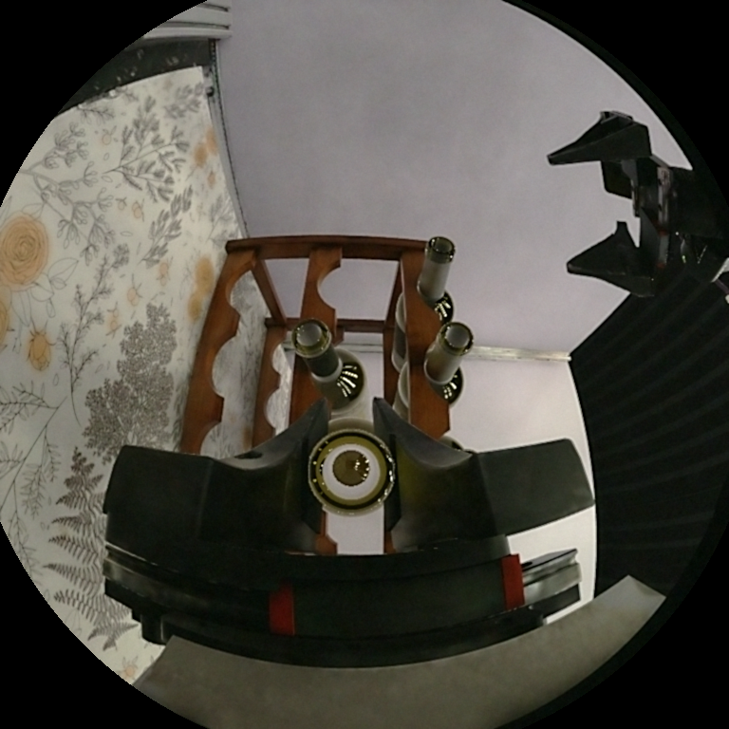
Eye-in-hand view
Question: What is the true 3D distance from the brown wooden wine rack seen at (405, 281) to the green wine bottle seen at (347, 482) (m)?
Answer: 0.265 m

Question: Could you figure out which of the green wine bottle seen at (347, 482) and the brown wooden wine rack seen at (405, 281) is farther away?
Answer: the green wine bottle

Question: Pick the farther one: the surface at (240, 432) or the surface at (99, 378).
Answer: the surface at (240, 432)

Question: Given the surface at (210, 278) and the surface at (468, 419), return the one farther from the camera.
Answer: the surface at (468, 419)

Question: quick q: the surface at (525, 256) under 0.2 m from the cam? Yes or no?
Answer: no

